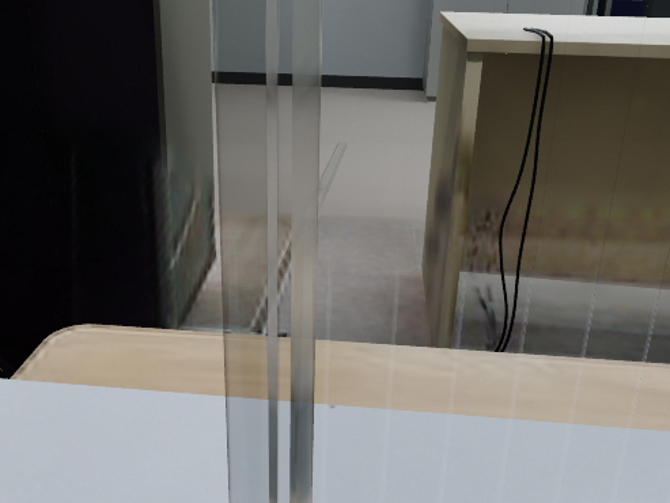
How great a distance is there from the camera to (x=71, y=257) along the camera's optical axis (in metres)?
1.52

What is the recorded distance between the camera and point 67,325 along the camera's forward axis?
1570 millimetres

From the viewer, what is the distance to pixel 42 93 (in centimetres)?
138.4

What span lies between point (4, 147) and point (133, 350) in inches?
41.78

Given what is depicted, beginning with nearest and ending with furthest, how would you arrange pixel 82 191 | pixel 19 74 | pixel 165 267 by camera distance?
pixel 19 74 < pixel 82 191 < pixel 165 267

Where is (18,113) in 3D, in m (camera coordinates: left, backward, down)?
(0.595, -1.343, -0.257)

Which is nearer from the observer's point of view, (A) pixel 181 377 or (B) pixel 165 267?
(A) pixel 181 377

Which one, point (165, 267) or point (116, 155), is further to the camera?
point (165, 267)

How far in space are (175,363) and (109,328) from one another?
0.07 meters

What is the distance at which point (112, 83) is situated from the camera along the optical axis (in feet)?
4.73

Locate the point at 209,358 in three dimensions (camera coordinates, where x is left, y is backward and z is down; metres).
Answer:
(0.083, -0.475, 0.069)

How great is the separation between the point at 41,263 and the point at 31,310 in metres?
0.12

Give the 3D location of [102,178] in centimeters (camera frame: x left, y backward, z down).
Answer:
(48.5, -150.0, -15.0)

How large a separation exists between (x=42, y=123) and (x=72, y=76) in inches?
4.22

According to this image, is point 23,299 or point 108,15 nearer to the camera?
point 108,15

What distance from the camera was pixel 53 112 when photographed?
1.40 metres

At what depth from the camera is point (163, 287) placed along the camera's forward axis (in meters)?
1.67

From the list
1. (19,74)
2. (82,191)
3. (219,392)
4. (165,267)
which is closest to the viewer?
(219,392)

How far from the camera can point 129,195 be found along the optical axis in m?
1.54

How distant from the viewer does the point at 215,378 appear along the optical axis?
453 mm

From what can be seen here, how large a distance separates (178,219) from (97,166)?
1.218ft

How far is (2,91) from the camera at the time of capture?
133.3 centimetres

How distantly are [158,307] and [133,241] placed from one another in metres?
0.18
